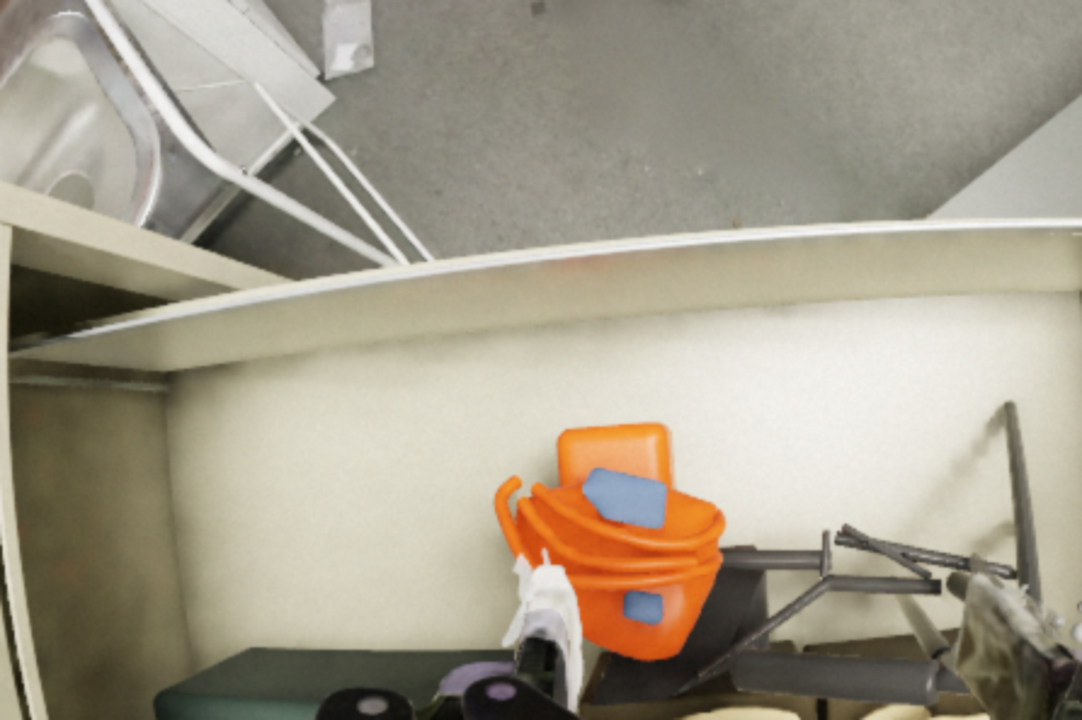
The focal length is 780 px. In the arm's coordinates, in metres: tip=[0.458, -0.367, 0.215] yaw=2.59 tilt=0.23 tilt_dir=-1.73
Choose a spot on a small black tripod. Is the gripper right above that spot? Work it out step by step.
Small black tripod: pixel (794, 680)
Spot straight below the gripper: (719, 485)
Gap right in the image ≈ 0.022 m
Gap up in the image ≈ -0.055 m
Image right, in the arm's axes = (cos(yaw), sin(yaw)) = (cos(2.59), sin(2.59)) = (-0.852, 0.524)
Image up, in the arm's axes = (-sin(yaw), cos(yaw)) = (-0.524, -0.852)
Move = gap right · image right + gap up · image up = 0.022 · (-0.852, 0.524) + (-0.055) · (-0.524, -0.852) = (0.010, 0.058) m
New position = tip + move = (0.458, -0.367) + (0.010, 0.058) = (0.468, -0.309) m
Length of the move = √(0.010² + 0.058²) = 0.059 m
Lined up (within 0.02 m)? 0.059 ≥ 0.02, so no
